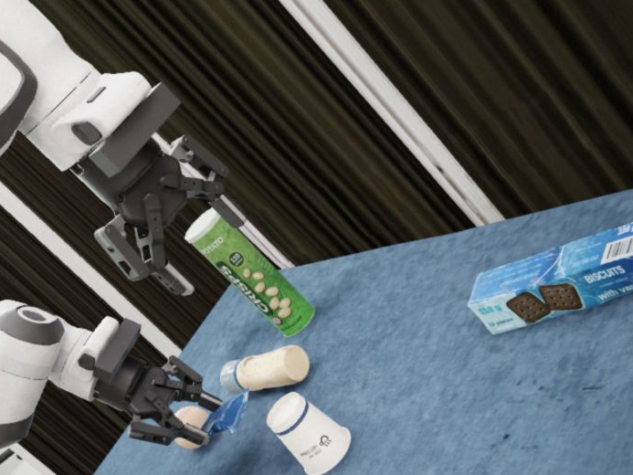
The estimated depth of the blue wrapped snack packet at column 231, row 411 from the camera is 1.158 m.
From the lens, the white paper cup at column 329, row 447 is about 1.059 m away.
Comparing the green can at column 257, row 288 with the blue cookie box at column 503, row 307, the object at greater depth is the green can.
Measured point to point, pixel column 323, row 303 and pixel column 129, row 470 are 0.439 m apart.
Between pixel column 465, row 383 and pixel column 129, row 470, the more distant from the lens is pixel column 129, row 470.
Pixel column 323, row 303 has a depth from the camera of 1.423 m.
